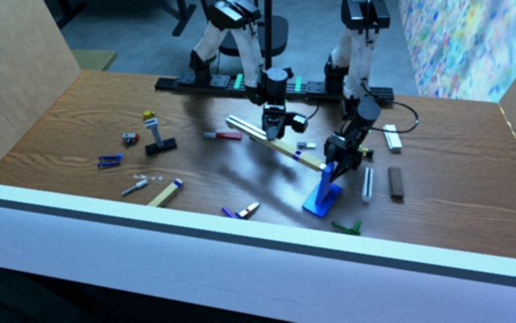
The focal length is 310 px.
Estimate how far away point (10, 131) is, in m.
1.042
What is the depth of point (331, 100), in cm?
116.1
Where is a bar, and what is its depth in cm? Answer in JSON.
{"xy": [317, 167], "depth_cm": 78.0}
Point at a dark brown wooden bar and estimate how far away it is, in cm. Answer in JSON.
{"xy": [396, 180], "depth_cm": 88.8}
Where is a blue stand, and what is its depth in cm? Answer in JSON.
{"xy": [326, 191], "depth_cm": 85.3}
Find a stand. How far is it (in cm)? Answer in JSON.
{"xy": [154, 147], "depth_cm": 101.8}
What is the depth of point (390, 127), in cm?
102.7
